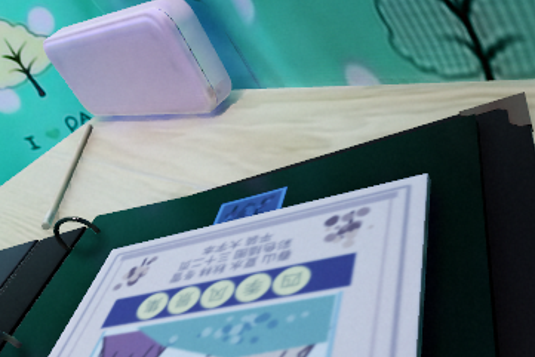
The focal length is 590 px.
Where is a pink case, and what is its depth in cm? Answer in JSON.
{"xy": [165, 61], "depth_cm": 41.8}
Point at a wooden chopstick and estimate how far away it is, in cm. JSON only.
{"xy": [67, 175], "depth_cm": 46.4}
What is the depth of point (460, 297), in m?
0.178
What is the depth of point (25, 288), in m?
0.340
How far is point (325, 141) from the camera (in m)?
0.319
